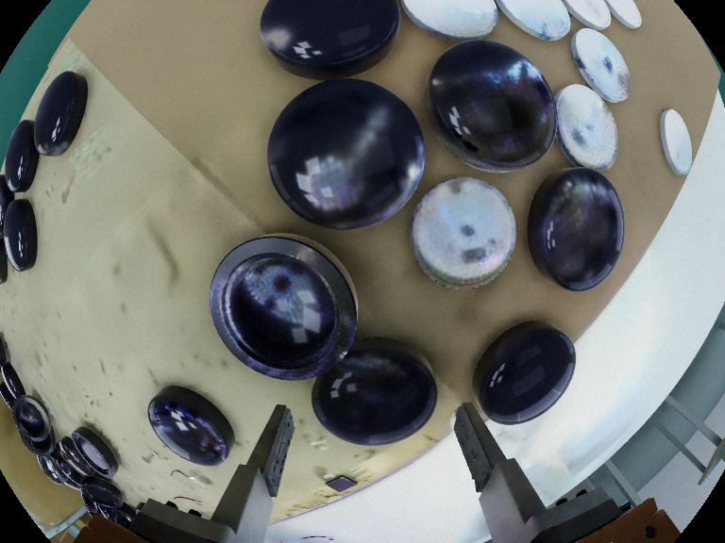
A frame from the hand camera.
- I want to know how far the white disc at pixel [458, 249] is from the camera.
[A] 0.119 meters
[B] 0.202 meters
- [A] 0.119 meters
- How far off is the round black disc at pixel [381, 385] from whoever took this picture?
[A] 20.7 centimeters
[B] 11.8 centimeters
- [B] 11.8 centimeters
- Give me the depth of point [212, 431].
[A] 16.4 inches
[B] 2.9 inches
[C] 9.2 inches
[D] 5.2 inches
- [D] 5.2 inches
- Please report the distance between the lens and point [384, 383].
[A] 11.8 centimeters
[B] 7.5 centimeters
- [A] 11.8 centimeters
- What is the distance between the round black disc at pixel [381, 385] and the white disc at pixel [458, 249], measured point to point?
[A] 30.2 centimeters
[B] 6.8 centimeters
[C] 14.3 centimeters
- [B] 6.8 centimeters
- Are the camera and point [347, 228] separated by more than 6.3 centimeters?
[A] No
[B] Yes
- [B] Yes
